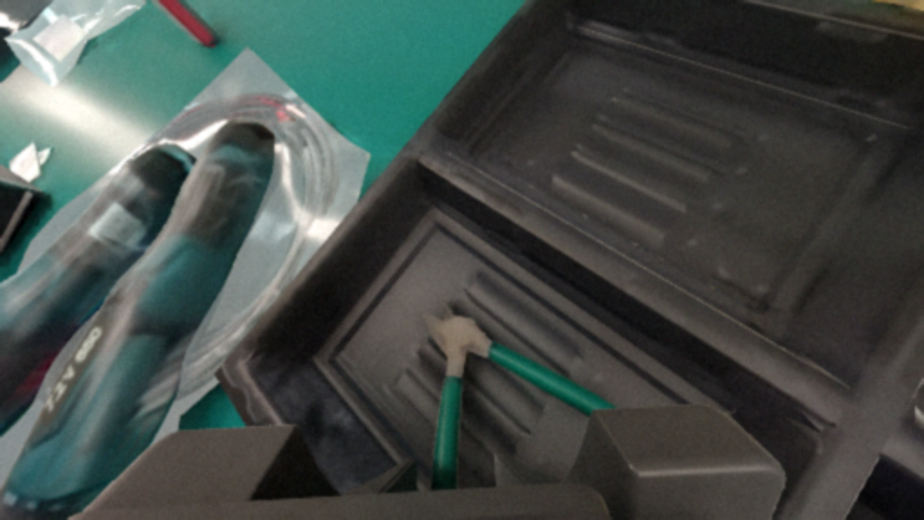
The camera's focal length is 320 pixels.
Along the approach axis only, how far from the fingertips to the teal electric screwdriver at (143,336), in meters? approximately 0.065 meters
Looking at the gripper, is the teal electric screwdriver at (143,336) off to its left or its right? left
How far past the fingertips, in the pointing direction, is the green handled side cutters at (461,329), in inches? approximately 2.0 inches
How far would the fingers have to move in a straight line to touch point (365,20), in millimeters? approximately 383 millimeters
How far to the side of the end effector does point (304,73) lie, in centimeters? left 14.2 centimeters
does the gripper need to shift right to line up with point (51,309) no
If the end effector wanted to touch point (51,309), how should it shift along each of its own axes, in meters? left 0.280 meters, then up 0.026 meters, then forward 0.107 meters
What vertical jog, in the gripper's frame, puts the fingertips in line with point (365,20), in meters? up 0.254 meters
